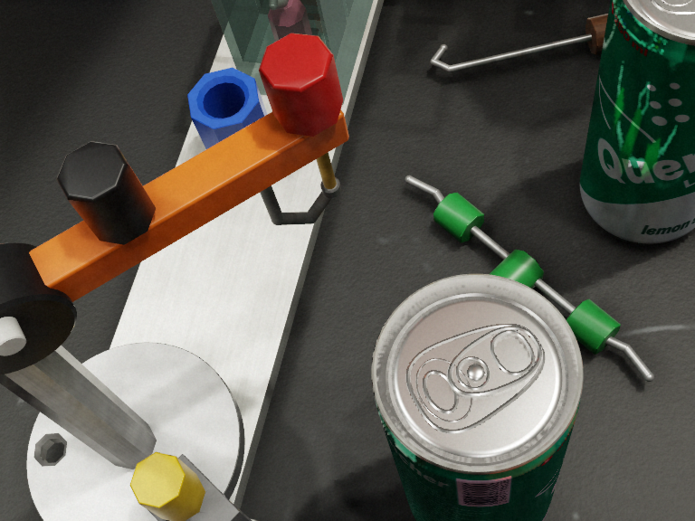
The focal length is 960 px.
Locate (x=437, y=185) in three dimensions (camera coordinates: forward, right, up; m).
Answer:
(0.411, 0.039, 0.032)

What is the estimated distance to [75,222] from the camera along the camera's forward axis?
16.78 inches

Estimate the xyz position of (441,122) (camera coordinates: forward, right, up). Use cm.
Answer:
(42.5, 4.2, 6.1)

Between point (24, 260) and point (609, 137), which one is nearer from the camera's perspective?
point (24, 260)

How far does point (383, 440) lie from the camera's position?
1.198 feet

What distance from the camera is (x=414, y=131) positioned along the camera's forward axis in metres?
0.42

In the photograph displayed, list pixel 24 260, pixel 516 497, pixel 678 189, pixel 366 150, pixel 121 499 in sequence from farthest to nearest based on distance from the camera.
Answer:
pixel 366 150, pixel 678 189, pixel 121 499, pixel 516 497, pixel 24 260

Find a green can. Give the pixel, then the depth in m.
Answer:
(492,431), 0.232 m

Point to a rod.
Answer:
[584,317]

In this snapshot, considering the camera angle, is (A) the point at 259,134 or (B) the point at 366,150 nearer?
(A) the point at 259,134

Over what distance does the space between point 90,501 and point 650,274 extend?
0.749ft

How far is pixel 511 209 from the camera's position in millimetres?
401

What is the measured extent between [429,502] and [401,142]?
19.3 centimetres

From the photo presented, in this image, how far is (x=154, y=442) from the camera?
324 mm

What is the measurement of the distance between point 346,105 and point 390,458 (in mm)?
155

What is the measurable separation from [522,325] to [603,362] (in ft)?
0.45

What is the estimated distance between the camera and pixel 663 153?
320 mm

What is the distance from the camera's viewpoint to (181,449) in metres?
0.32

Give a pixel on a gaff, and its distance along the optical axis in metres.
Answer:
(599, 27), 0.416 metres

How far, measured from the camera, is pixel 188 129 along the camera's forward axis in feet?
1.45
